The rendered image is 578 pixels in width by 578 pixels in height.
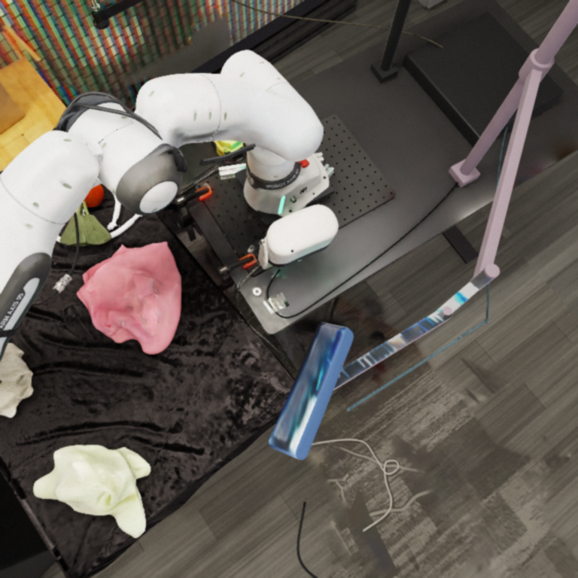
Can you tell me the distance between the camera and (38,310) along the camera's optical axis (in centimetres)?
117.7

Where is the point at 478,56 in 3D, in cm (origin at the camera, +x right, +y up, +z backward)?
(55.6, 68.4, -148.0)

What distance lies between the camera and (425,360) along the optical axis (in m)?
0.742

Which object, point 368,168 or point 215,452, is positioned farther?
point 368,168

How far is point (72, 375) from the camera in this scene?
1138mm

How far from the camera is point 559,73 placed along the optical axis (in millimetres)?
1536

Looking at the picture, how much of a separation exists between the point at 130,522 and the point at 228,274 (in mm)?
588

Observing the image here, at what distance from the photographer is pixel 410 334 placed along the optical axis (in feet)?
2.501

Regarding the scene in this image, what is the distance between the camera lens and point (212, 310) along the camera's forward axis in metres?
1.200

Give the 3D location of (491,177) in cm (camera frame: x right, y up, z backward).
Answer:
(56.6, 31.0, -140.7)

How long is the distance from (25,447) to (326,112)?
1.147 meters

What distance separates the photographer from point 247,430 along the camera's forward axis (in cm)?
111.9

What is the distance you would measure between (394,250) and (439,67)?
0.579 m

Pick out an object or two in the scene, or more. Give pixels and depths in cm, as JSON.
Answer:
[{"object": "pale green cloth", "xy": [83, 483], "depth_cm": 95.8}, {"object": "pink cloth", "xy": [121, 311], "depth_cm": 115.0}]

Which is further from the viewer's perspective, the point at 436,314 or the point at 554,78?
the point at 554,78

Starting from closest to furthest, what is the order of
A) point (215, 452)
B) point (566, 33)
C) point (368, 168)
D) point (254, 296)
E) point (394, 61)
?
point (566, 33) → point (215, 452) → point (254, 296) → point (368, 168) → point (394, 61)

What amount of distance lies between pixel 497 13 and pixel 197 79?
126.0 cm

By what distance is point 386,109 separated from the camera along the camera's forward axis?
1.467 m
